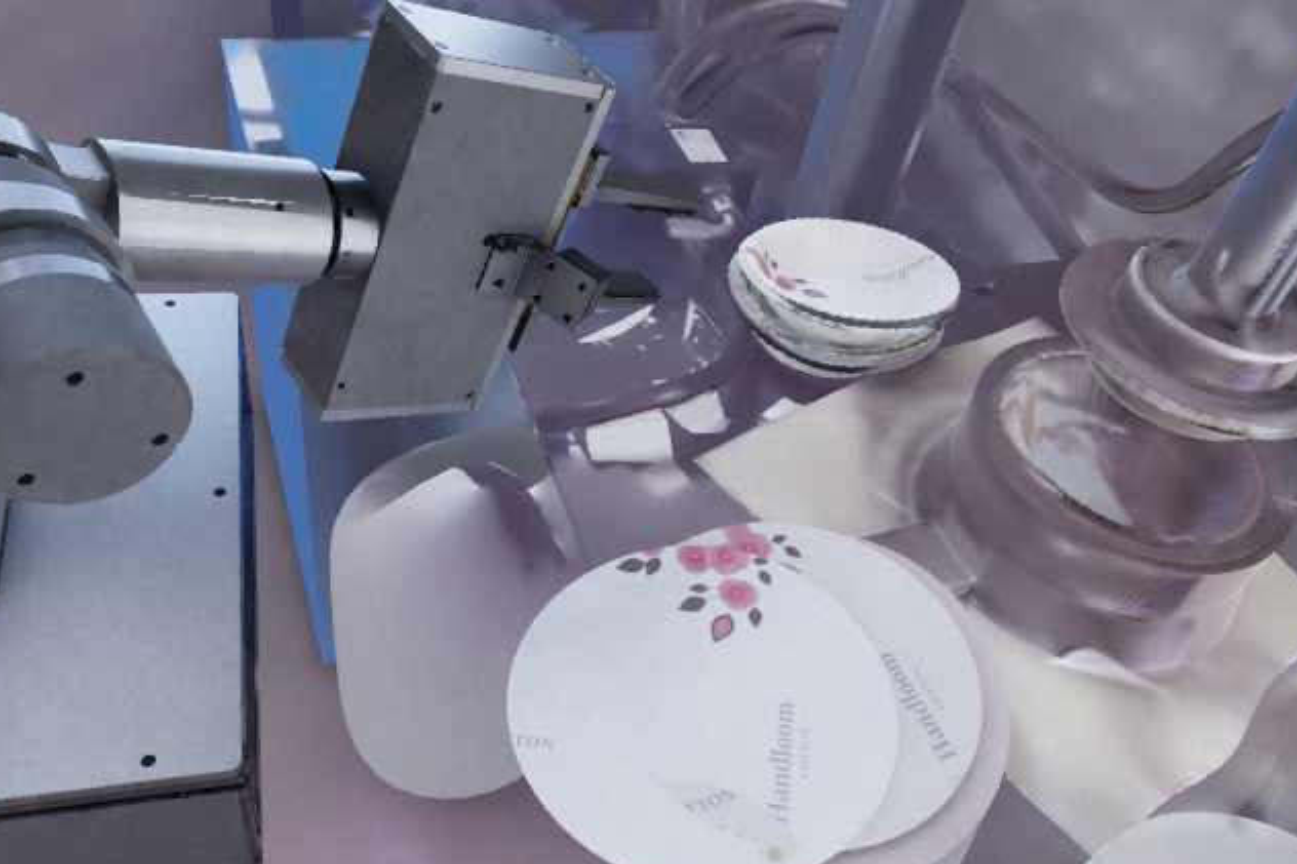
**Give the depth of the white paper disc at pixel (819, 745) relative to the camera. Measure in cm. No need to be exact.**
57 cm

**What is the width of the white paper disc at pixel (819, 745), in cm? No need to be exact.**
19 cm

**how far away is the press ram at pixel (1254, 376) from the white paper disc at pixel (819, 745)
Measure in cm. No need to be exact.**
30 cm

